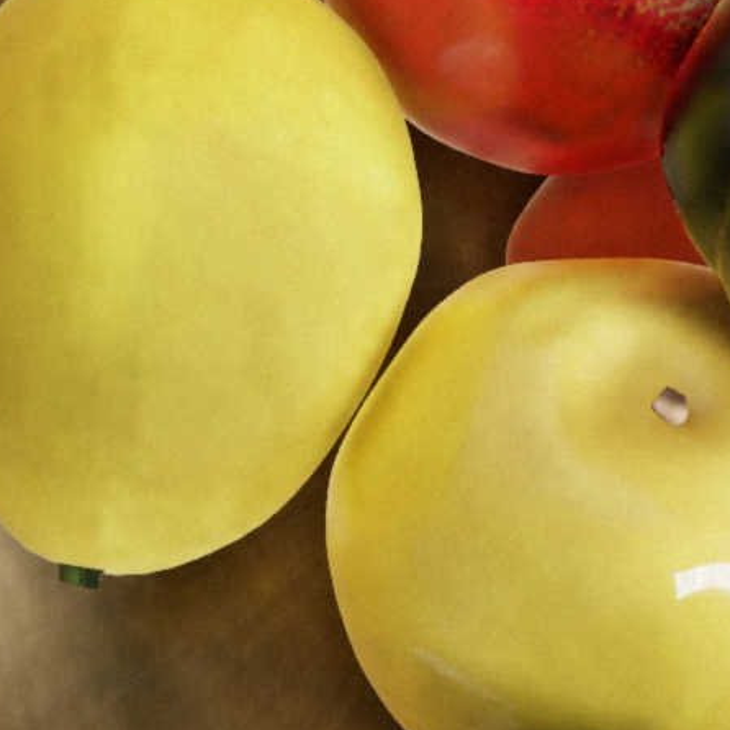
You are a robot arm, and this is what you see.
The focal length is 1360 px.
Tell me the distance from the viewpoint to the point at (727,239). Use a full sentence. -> From the lens, the point at (727,239) is about 151 mm away.
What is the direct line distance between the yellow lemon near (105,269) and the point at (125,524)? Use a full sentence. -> Taking depth into account, the yellow lemon near (105,269) and the point at (125,524) are 34 mm apart.
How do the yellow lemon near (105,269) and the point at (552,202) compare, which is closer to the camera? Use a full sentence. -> When the yellow lemon near (105,269) and the point at (552,202) are compared by distance to the camera, the closer is the yellow lemon near (105,269).
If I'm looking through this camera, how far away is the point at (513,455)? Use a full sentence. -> From where the picture was taken, the point at (513,455) is about 158 mm away.
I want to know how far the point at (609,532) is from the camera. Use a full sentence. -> In this image, the depth of the point at (609,532) is roughly 153 mm.
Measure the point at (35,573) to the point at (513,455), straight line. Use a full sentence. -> The point at (35,573) and the point at (513,455) sit about 84 mm from each other.
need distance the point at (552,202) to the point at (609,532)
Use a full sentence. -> The real-world distance between the point at (552,202) and the point at (609,532) is approximately 74 mm.
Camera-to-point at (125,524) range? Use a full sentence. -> The camera sees the point at (125,524) at a depth of 171 mm.
